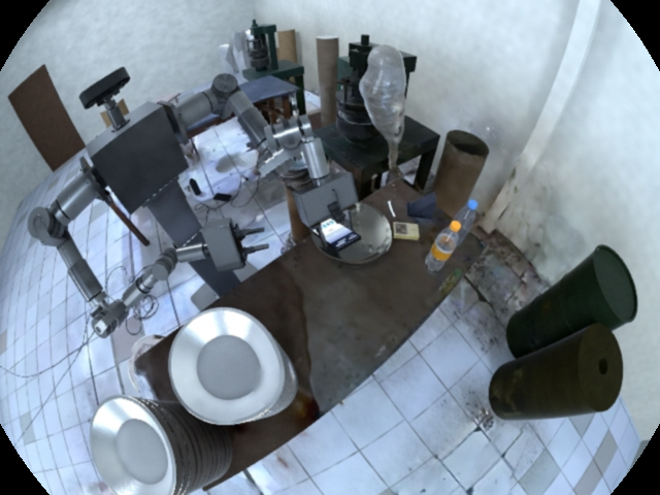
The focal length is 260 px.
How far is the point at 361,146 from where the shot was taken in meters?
1.234

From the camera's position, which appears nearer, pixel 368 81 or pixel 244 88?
pixel 368 81

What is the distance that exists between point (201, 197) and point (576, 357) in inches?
110.78

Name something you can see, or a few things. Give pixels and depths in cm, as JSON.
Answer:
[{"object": "printed rectangular packet", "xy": [411, 231], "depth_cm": 86.9}, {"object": "phone stand", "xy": [427, 209], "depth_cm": 89.4}]

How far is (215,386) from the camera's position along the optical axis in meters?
0.434

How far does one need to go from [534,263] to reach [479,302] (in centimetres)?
69.9

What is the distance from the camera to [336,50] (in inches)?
62.25

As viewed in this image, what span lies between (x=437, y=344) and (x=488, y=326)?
0.409m

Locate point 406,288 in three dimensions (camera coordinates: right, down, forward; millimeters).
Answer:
(240, 127, 773)

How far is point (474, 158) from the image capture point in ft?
3.727

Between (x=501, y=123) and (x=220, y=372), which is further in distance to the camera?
(x=501, y=123)

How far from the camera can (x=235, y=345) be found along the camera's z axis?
484mm

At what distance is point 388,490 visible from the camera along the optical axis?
935mm

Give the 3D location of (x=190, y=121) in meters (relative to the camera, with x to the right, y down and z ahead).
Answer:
(-0.480, -0.434, 0.721)

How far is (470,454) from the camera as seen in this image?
1.001m

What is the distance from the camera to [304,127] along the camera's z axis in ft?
1.688

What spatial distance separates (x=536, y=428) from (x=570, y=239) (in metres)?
1.321

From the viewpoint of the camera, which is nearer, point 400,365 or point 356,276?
point 356,276
